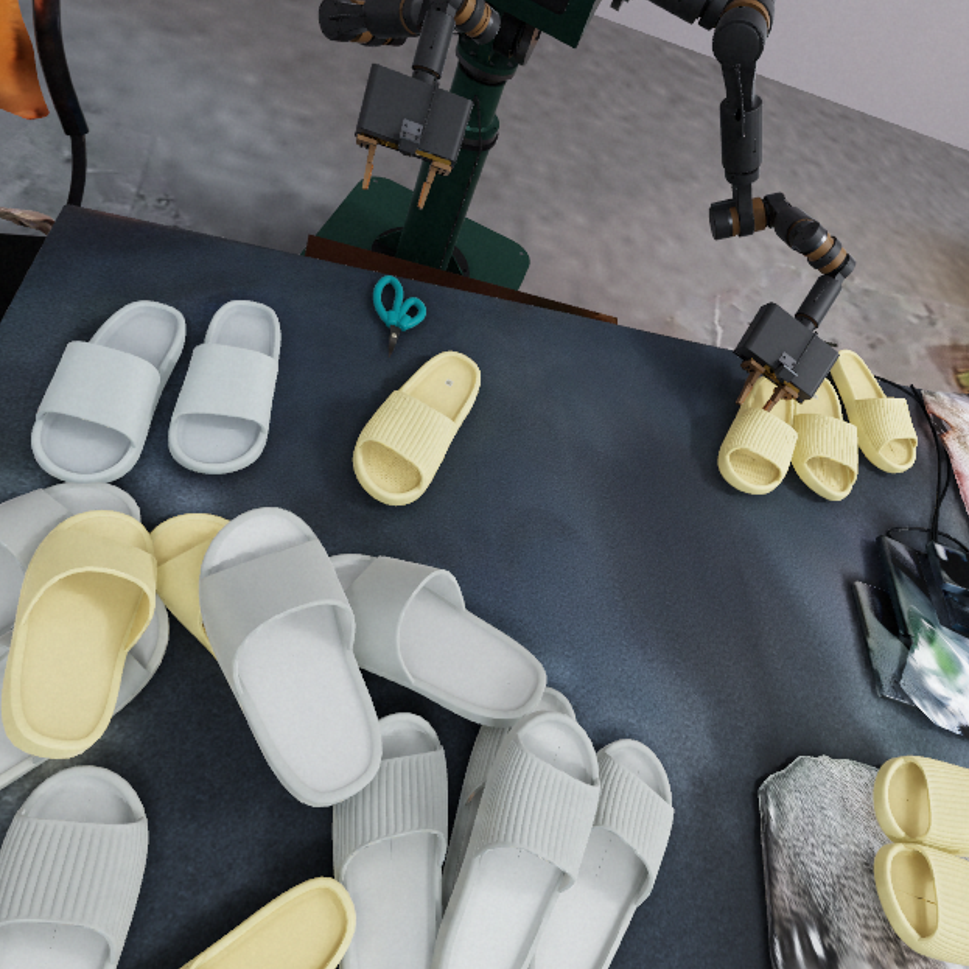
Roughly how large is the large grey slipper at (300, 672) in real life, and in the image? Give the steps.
True size ≈ 28.1 cm
Opposite edges: (234, 518), (352, 794)
Size in the image = √((352 − 234)² + (794 − 518)²) = 300 px
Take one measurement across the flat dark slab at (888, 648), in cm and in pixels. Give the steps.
True size ≈ 16.8 cm
Opposite edges: (873, 586), (903, 705)
Size in the image = √((903 − 873)² + (705 − 586)²) = 123 px
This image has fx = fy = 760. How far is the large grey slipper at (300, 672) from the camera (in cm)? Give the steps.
Depth = focal length × true size ÷ size in the image = 760 × 28.1 ÷ 300 = 71.2 cm
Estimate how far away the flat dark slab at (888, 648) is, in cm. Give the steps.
Depth = focal length × true size ÷ size in the image = 760 × 16.8 ÷ 123 = 103.8 cm
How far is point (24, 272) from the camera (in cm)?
134.6
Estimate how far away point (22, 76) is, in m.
1.28
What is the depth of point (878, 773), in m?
0.92
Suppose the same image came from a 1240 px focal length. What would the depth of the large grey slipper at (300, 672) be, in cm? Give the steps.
Depth = focal length × true size ÷ size in the image = 1240 × 28.1 ÷ 300 = 116.1 cm
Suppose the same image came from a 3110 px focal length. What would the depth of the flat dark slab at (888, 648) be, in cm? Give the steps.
Depth = focal length × true size ÷ size in the image = 3110 × 16.8 ÷ 123 = 424.8 cm
